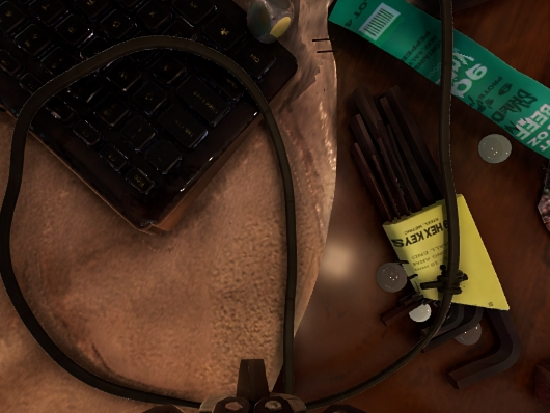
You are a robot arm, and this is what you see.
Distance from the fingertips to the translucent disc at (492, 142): 8.2 inches.
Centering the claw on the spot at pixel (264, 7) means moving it 0.3 inches to the right and 7.5 inches up.
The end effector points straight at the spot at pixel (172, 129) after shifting 1.7 inches to the left and 4.9 inches up.
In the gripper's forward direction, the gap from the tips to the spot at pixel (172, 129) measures 0.6 inches.
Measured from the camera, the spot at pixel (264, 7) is 6.2 inches away.
